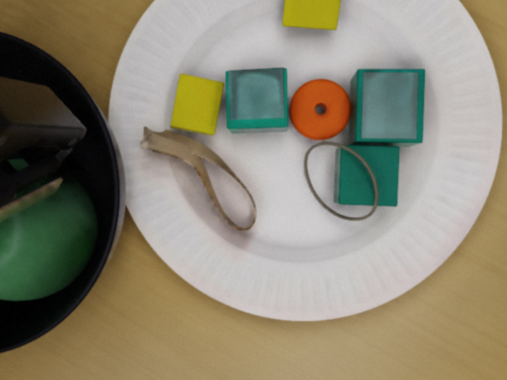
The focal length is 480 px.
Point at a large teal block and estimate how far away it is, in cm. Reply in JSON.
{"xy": [400, 107], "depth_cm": 26.4}
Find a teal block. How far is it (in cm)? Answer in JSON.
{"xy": [260, 109], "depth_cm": 27.3}
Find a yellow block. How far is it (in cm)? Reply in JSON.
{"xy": [309, 11], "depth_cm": 27.6}
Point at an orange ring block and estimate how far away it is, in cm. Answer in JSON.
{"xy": [331, 127], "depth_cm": 28.3}
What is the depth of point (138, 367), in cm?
31.1
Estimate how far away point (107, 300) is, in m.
0.312
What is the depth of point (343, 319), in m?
0.298
